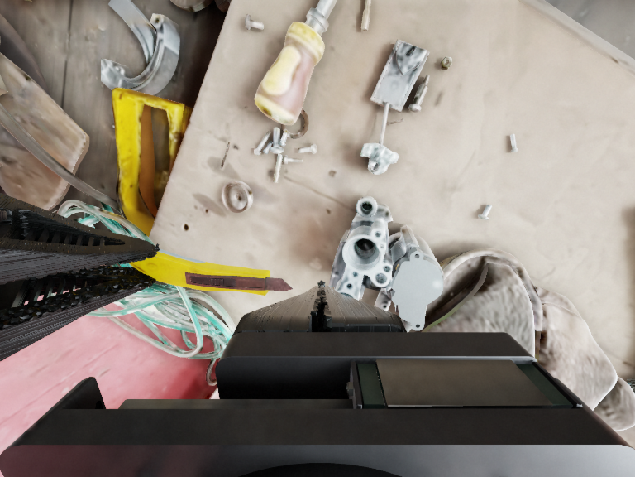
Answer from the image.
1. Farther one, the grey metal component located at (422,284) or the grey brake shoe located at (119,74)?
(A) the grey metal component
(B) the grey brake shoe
B
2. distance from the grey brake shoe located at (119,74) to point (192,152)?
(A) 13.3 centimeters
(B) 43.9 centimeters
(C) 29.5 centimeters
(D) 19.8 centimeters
D
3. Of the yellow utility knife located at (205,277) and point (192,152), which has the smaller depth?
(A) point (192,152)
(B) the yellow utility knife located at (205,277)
B
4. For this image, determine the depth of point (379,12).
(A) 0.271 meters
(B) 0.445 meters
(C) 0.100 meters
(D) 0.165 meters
D
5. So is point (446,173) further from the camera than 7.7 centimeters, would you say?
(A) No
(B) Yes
B
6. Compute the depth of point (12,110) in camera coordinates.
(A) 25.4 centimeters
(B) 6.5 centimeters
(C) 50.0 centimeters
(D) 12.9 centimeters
A
